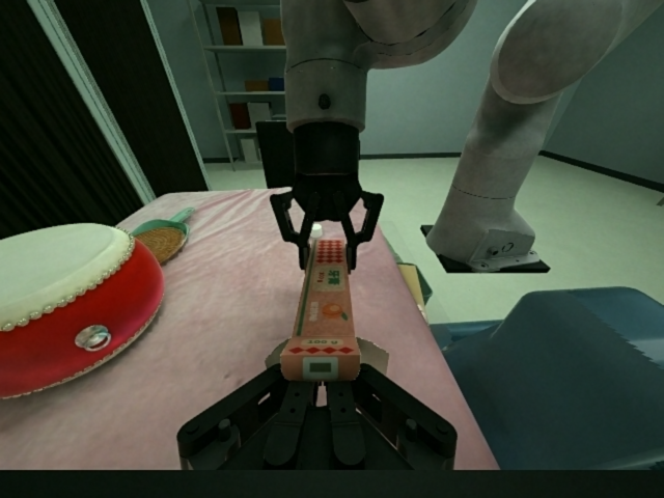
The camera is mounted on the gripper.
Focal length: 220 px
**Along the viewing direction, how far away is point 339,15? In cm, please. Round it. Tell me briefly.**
Point 339,15 sits 19 cm from the camera.

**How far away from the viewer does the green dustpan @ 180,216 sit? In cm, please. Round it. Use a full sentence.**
The image puts the green dustpan @ 180,216 at a depth of 58 cm.

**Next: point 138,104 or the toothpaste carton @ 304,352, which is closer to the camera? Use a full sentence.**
From the camera's viewpoint, the closer of point 138,104 and the toothpaste carton @ 304,352 is the toothpaste carton @ 304,352.

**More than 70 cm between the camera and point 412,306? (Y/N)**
N

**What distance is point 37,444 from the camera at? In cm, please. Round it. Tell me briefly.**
The z-distance from the camera to point 37,444 is 23 cm.

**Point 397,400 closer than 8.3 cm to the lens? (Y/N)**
N

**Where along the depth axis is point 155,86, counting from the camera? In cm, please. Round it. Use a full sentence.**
In this image, the depth of point 155,86 is roughly 139 cm.

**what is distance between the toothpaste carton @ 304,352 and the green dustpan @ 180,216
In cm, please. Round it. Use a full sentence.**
The segment joining the toothpaste carton @ 304,352 and the green dustpan @ 180,216 has a length of 62 cm.

